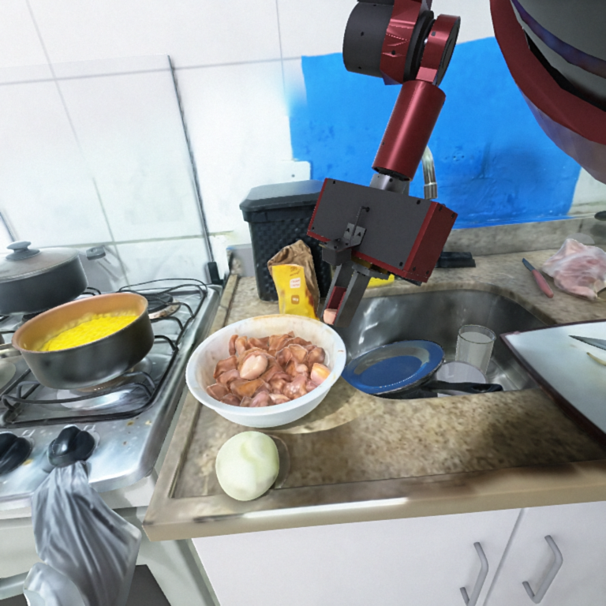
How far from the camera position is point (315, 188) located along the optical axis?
0.653 m

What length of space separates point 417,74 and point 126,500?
59.6 centimetres

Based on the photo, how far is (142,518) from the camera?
1.432 ft

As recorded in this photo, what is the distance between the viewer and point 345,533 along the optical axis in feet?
1.296

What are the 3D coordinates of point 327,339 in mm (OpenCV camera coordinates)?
(35, 53, 480)

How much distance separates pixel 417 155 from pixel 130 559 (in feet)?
1.905

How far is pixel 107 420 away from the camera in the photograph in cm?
46.7

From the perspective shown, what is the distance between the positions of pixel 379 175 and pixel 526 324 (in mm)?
492

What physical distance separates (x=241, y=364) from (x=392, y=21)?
0.412 m

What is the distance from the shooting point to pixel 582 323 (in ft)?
1.786

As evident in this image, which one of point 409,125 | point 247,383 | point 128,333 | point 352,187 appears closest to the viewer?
point 409,125

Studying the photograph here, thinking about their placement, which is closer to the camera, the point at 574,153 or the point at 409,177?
the point at 574,153

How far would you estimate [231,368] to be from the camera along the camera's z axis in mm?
456

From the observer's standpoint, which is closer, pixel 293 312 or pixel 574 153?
pixel 574 153

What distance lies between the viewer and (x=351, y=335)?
77.2 cm

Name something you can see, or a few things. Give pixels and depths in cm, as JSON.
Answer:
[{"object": "cloth", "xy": [106, 555], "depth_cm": 38.9}, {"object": "plate", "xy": [409, 360], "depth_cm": 69.3}, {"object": "white cutting board", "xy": [543, 349], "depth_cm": 49.6}]

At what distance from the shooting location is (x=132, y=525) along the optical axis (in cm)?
42.4

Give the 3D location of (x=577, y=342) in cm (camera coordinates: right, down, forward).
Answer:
(41.4, 6.0, 50.2)
